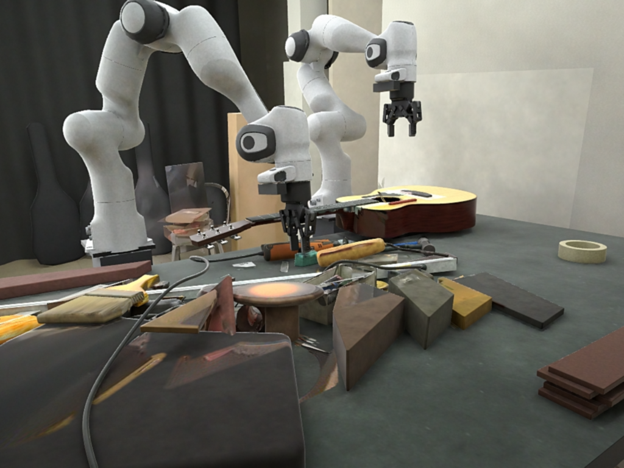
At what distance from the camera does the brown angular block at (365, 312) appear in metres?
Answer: 0.710
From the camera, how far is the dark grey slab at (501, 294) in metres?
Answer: 0.894
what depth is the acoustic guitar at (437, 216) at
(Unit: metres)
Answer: 1.393
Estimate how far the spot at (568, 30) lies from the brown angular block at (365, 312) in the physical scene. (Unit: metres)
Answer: 1.302
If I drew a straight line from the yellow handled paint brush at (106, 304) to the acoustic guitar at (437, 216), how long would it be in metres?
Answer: 0.970
